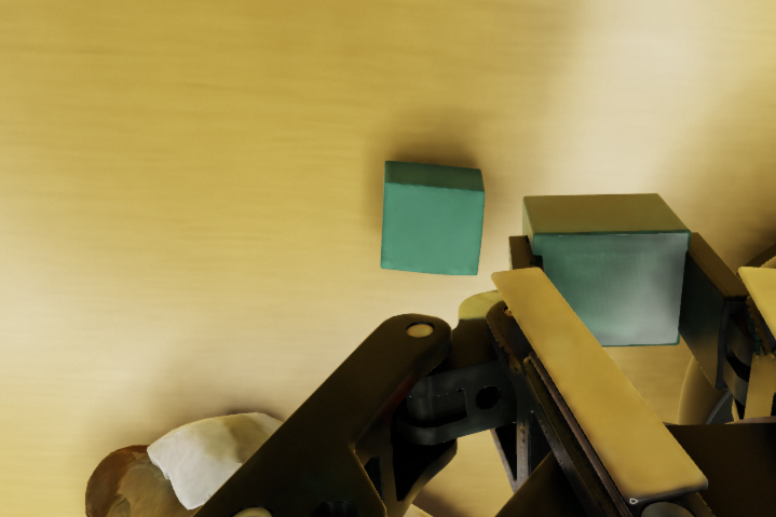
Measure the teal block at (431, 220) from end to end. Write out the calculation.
Physical span: about 3.9 cm
Endpoints: (428, 272), (435, 164)
Apparent span = sqrt((435 - 428)^2 + (272 - 164)^2) = 108 px
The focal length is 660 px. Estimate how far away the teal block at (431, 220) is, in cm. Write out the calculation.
Distance = focal length * physical span / apparent span = 660 * 3.9 / 108 = 23.8 cm
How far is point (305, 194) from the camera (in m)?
0.246
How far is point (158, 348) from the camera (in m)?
0.272
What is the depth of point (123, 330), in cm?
26.7
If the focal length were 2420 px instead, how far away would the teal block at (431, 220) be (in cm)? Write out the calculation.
Distance = focal length * physical span / apparent span = 2420 * 3.9 / 108 = 87.4 cm
